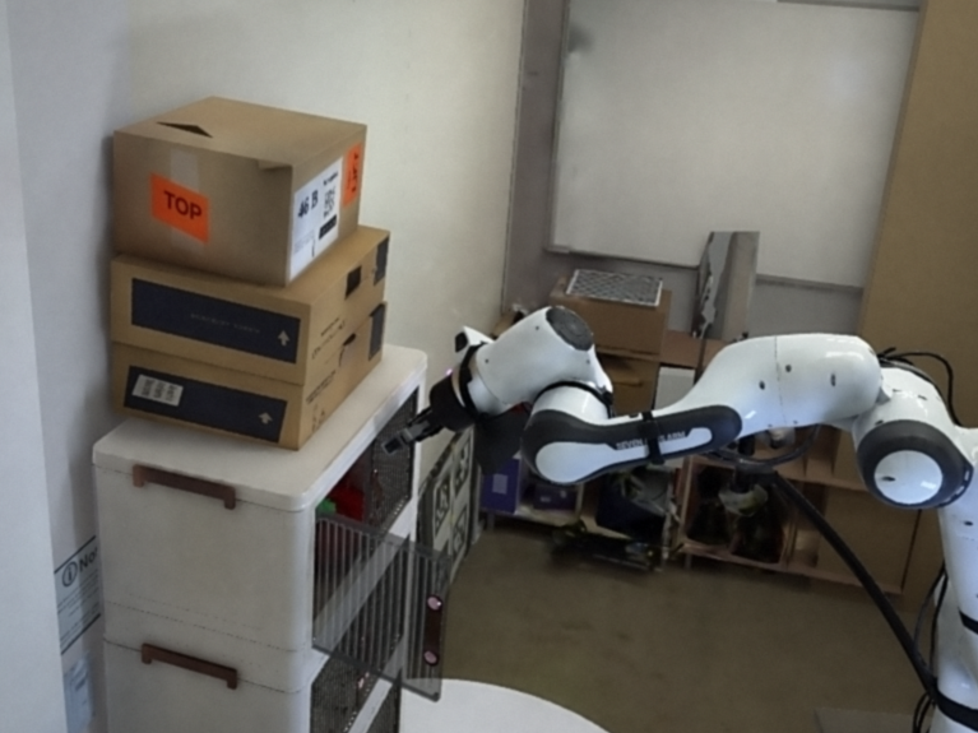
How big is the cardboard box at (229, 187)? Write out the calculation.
Physical size ~ 34.3 cm
Edges: (113, 166), (359, 212)
Size in the image = sqrt((359 - 113)**2 + (212 - 166)**2) = 250 px
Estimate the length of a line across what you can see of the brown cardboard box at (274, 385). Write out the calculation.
Physical size ~ 36.0 cm
Edges: (113, 409), (371, 371)
Size in the image = sqrt((371 - 113)**2 + (409 - 371)**2) = 261 px
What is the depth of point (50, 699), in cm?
113.8
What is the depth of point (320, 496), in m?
1.319
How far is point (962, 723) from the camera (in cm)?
136.6
